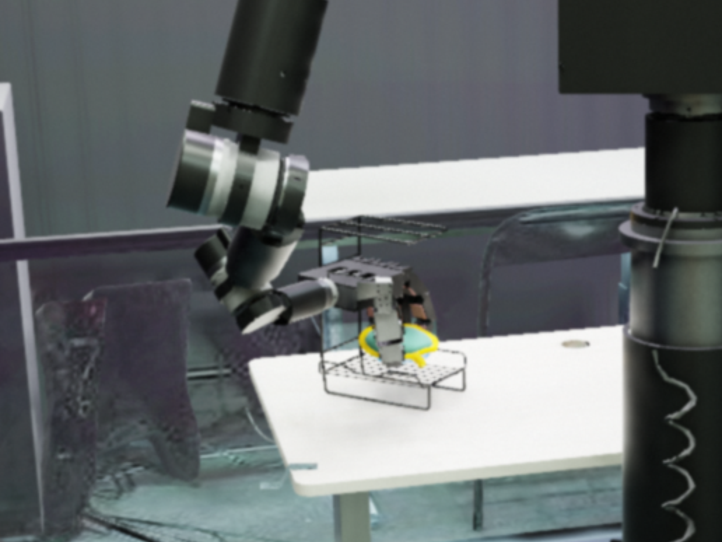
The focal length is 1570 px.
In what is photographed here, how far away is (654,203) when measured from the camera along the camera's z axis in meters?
1.882

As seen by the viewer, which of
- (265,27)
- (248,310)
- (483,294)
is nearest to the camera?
(265,27)

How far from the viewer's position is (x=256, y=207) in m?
1.879

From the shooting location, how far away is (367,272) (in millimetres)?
2356

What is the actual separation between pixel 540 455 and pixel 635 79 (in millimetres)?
594

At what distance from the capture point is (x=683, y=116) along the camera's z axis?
6.041 ft

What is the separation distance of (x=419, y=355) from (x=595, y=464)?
0.340 meters

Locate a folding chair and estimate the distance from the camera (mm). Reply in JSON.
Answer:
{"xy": [508, 245], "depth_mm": 3475}

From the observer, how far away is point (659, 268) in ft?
6.136

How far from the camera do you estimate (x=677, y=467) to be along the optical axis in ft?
6.168

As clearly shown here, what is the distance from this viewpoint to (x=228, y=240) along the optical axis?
7.025ft

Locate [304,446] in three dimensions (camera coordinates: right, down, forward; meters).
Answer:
(-0.081, 0.249, 2.233)

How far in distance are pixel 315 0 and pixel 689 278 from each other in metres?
0.550

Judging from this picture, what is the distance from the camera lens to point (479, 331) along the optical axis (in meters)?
3.515

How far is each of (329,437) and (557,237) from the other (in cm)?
135.7

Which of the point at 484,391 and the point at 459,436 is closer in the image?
the point at 459,436

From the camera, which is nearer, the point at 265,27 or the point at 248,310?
the point at 265,27

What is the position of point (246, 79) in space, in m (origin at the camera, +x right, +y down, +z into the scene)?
(-0.134, -0.226, 1.852)
